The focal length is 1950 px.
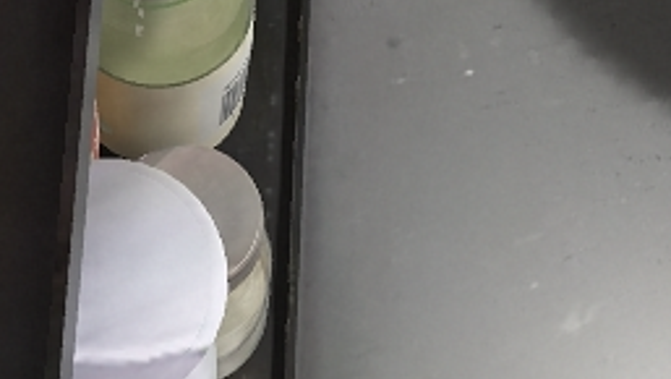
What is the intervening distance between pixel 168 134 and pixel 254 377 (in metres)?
0.074

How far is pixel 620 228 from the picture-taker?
596 millimetres

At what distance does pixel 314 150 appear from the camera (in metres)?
0.597

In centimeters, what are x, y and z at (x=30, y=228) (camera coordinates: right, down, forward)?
(-4.2, 0.5, 26.7)

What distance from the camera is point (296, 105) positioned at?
591 millimetres

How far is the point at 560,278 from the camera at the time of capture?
58.9 cm

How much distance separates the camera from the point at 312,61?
608 millimetres

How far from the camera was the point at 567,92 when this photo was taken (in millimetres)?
610

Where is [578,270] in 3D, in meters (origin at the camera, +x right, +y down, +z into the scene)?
(0.073, 0.024, 0.590)

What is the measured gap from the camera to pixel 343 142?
23.58 inches

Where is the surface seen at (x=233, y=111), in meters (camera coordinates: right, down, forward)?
(-0.030, -0.023, 0.571)

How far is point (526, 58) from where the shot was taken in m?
0.613

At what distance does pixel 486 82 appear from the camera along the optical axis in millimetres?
609
